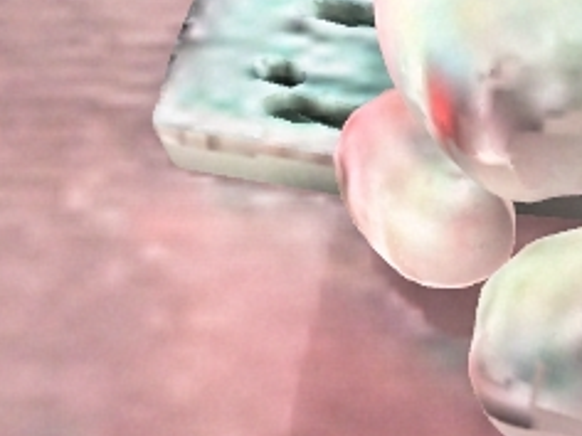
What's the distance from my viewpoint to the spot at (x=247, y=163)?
331 mm

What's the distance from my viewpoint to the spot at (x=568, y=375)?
255 mm

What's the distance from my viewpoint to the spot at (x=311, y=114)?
340 mm

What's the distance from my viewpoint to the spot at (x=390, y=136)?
285 mm

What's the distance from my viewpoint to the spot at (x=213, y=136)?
328 mm

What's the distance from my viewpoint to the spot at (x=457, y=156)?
266 mm

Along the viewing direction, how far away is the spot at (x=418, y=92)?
267 mm

